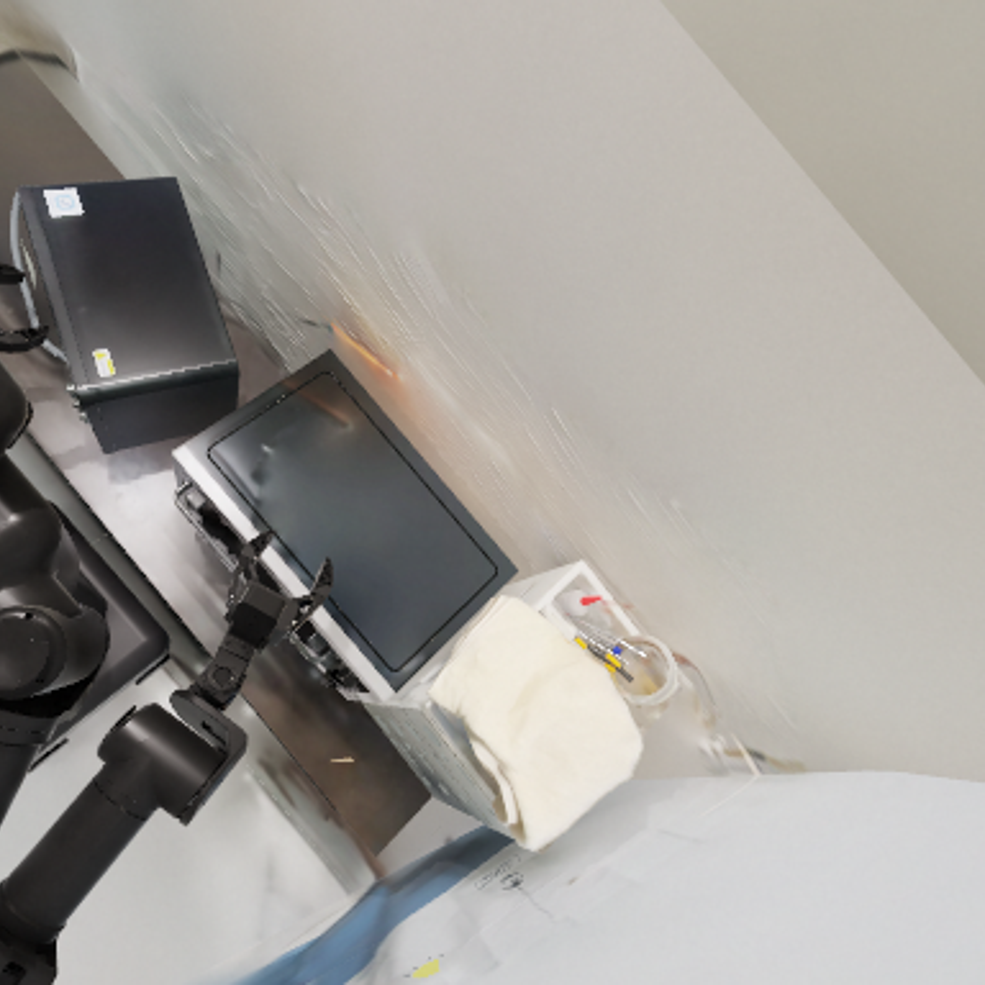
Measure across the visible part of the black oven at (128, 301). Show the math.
Physical size ≈ 26.9 cm
Edges: (56, 326), (209, 275)
Size in the image = sqrt((209 - 56)^2 + (326 - 275)^2) = 161 px
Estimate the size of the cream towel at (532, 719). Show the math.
Physical size ≈ 29.2 cm
Edges: (463, 633), (597, 800)
Size in the image = sqrt((597 - 463)^2 + (800 - 633)^2) = 214 px
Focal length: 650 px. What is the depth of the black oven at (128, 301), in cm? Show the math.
Distance from the camera = focal length * physical size / size in the image = 650 * 26.9 / 161 = 108.6 cm
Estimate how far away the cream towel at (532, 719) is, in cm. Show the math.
Distance from the camera = focal length * physical size / size in the image = 650 * 29.2 / 214 = 88.7 cm
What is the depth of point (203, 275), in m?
1.19
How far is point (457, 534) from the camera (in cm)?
114.4
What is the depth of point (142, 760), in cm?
68.1
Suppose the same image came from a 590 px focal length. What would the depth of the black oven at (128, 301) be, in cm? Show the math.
Distance from the camera = focal length * physical size / size in the image = 590 * 26.9 / 161 = 98.6 cm
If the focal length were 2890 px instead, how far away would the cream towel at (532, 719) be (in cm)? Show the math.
Distance from the camera = focal length * physical size / size in the image = 2890 * 29.2 / 214 = 394.3 cm
